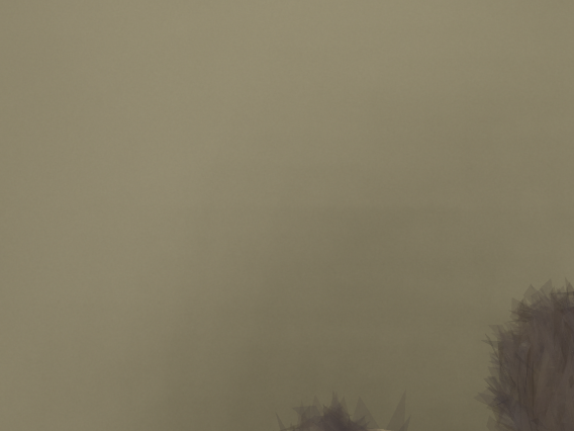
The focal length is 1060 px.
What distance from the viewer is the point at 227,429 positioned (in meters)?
0.311

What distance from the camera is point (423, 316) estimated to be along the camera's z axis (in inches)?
13.15

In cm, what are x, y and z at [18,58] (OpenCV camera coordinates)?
(-10.1, -5.9, 40.0)

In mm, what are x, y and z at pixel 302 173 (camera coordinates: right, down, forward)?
(5, -15, 368)

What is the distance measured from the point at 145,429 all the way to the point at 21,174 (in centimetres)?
10.6

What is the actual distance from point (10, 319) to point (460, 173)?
0.157 meters

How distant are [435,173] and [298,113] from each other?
0.055 meters

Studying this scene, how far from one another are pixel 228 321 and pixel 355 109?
3.87 inches

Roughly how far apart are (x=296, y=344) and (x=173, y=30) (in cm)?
14.5

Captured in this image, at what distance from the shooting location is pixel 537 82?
1.292 ft

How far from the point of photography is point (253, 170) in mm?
368

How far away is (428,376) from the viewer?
32.2 centimetres

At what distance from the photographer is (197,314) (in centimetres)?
33.4

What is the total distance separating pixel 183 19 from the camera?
41.3 cm

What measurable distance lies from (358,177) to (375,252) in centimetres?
3.1

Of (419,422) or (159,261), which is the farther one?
(159,261)

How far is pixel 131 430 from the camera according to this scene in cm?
31.1

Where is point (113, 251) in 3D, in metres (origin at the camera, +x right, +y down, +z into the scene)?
(-0.056, 0.012, 0.348)

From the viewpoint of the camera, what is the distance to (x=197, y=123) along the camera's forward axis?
0.381 m
